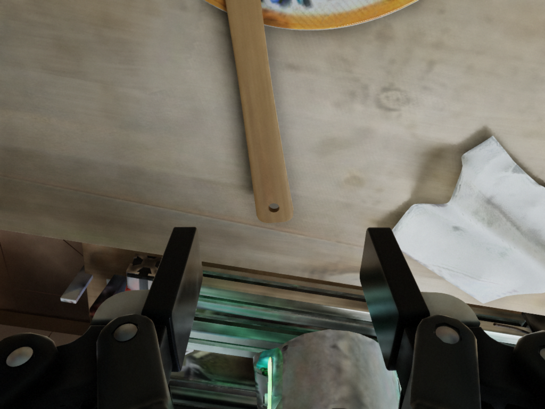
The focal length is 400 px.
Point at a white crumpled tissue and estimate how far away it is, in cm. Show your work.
Position in the image: (478, 248)
Edge pixels: (446, 280), (541, 185)
Apparent size = sqrt((541 - 446)^2 + (280 - 185)^2) = 134 px
Physical size: about 11.4 cm
Distance from the camera = focal length * physical size / apparent size = 400 * 11.4 / 134 = 34.0 cm
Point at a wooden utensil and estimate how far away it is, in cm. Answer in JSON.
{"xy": [249, 46], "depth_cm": 25.1}
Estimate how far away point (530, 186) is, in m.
0.31
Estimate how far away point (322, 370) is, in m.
0.41
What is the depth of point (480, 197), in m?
0.31
